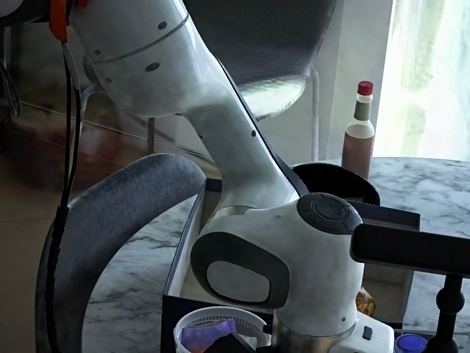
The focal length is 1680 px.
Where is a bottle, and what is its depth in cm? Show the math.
Location: (352, 153)
Edge pixels: (344, 134), (373, 138)
Size in pixels = sqrt((373 - 344)**2 + (138 - 134)**2) = 29 px
Real size ~ 4.5 cm
Distance = focal length * real size / size in pixels = 1680 * 4.5 / 29 = 260.7 cm
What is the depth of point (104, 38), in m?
1.625
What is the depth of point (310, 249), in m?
1.699
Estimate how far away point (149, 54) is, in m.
1.629
